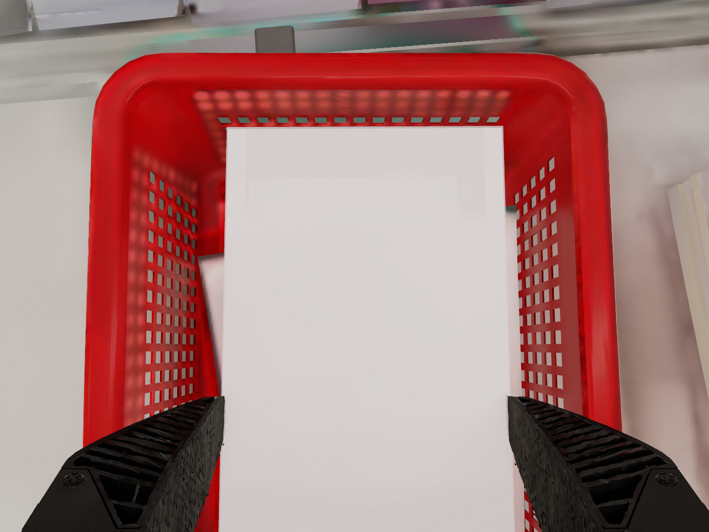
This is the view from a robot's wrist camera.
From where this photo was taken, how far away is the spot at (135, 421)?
23.4 cm
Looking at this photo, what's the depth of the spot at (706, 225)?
27.8 cm
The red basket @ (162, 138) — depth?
25.9 cm
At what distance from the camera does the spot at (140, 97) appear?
23.7 cm
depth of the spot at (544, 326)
26.1 cm
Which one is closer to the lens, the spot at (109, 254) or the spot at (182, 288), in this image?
the spot at (109, 254)
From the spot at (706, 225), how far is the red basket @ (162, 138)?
23.1 cm
